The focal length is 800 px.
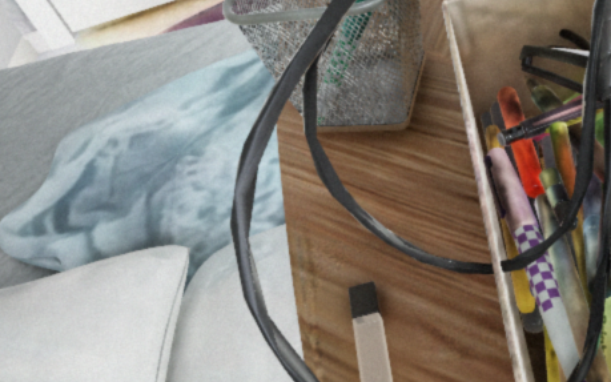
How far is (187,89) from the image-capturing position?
1.315 m

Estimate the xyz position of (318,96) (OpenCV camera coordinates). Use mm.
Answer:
(8, -57, 483)

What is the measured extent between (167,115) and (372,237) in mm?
898

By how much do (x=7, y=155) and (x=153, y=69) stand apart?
31.0cm

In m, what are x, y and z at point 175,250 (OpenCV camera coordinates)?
(-0.156, 0.072, 0.965)

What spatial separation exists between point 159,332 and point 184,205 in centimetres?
29.1

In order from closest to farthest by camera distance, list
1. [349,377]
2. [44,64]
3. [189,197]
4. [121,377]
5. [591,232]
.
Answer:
[591,232], [349,377], [121,377], [189,197], [44,64]

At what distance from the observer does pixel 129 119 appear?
4.393ft

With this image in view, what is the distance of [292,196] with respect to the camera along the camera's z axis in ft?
1.623

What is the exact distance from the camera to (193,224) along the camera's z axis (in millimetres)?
1090

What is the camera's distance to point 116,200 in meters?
1.208

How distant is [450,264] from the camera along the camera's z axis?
295mm

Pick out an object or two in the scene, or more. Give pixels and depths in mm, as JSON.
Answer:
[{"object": "dark propelling pencil", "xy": [510, 136], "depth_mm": 370}, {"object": "checkered marker", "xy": [517, 213], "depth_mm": 351}, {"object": "mesh pen holder", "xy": [401, 63], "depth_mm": 457}]

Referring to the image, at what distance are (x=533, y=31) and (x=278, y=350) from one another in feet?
0.774

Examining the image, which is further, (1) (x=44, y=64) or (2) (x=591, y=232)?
(1) (x=44, y=64)

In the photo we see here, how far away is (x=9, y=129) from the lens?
155.1cm

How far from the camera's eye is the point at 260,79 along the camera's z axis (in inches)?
49.88

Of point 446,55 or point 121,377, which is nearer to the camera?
point 446,55
